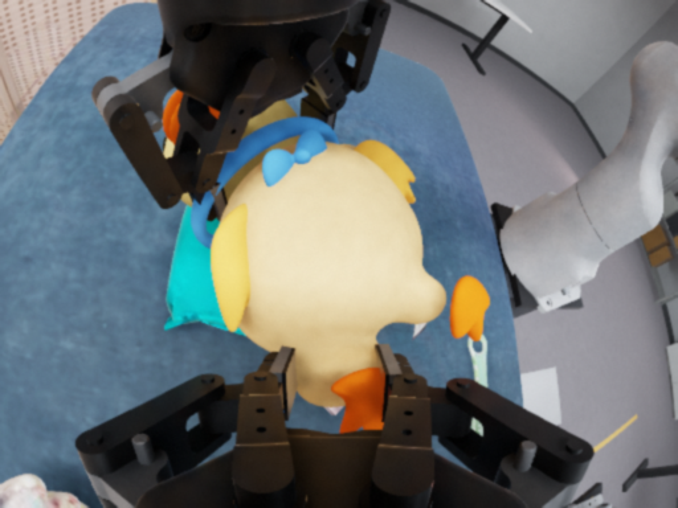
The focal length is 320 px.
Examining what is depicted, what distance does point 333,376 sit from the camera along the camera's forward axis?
131mm

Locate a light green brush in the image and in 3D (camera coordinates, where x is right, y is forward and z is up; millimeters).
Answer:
(481, 380), at (162, 320, -144)

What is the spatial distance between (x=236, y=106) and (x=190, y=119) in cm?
2.9

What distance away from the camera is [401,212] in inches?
5.64

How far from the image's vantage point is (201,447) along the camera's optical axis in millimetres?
87

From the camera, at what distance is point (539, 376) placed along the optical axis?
0.411 meters

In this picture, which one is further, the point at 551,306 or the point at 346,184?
the point at 551,306

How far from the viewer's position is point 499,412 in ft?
0.260

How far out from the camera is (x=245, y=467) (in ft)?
0.164

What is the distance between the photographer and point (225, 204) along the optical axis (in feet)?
0.526

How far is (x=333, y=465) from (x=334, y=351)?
7.4cm

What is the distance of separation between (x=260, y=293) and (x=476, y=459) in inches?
4.13

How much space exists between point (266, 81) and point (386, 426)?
0.117m

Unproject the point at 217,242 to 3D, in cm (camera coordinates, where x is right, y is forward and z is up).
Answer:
(-5.1, 12.9, 0.5)

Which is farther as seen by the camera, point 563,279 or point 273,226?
point 563,279

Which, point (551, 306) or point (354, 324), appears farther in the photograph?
point (551, 306)

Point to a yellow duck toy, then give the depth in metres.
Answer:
[334, 285], 0.128 metres

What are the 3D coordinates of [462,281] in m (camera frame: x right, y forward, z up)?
(0.054, 0.133, -0.012)

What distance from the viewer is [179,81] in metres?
0.086
